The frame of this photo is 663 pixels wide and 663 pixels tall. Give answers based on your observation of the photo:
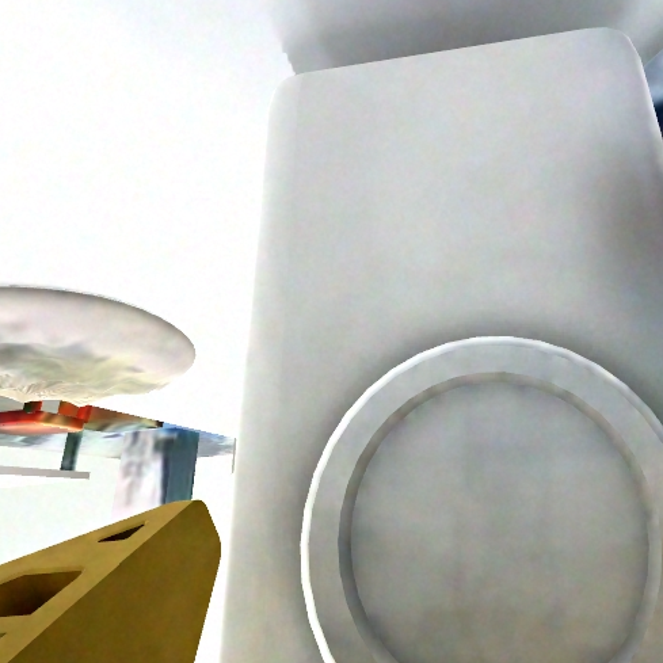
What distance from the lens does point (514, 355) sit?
0.097 m

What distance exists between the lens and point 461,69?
6.13 inches

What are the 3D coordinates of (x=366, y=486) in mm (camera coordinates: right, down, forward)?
(9, 30, 103)

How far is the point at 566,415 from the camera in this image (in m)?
0.092

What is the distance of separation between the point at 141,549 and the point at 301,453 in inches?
2.11

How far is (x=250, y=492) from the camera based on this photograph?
5.42 inches

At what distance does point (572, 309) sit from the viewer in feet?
0.389

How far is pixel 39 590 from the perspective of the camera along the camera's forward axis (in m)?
0.086

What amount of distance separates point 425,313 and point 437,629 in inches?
2.86

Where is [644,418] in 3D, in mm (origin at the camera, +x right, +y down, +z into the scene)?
(60, 17, 84)

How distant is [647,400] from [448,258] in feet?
0.210

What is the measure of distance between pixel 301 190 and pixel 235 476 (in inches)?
3.34

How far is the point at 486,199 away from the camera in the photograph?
0.138 metres

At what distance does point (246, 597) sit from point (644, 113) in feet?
0.558

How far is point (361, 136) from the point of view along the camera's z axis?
161 millimetres

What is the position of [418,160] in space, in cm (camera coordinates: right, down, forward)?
(2.9, -5.4, 15.0)

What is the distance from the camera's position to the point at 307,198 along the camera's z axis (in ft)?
0.526

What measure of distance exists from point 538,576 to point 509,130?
0.122m
